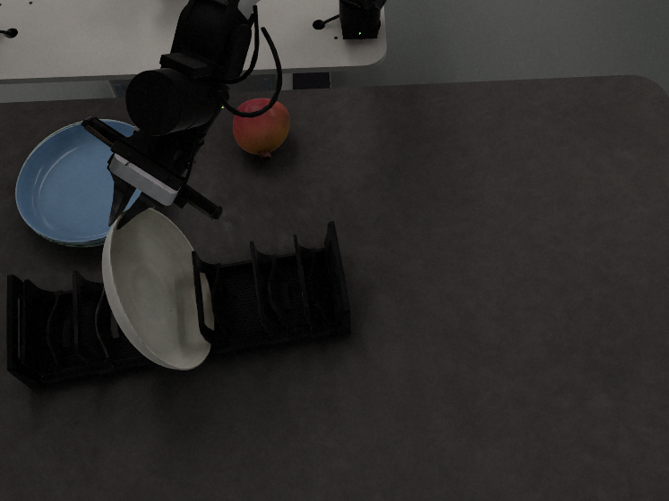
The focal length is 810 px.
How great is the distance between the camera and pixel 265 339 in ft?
3.24

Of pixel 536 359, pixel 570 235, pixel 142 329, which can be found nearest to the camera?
pixel 142 329

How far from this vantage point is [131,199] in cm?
107.9

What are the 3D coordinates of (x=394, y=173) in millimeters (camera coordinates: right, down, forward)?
(82, -106, 1108)

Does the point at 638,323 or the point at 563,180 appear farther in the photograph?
the point at 563,180

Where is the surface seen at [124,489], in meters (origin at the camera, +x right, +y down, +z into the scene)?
(-0.241, 0.275, 0.933)

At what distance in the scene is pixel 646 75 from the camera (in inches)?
82.16

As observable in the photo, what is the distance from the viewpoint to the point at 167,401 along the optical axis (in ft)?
3.21

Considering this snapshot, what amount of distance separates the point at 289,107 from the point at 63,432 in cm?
53.0

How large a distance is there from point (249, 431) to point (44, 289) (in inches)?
13.00

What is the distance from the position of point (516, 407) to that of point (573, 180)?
12.93 inches

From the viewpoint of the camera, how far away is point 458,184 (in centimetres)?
109.8

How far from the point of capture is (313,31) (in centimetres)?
122.2

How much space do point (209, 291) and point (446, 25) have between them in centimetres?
140.2

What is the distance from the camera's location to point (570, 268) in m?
1.04

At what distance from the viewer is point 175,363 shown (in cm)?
92.8

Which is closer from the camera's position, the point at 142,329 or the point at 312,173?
the point at 142,329
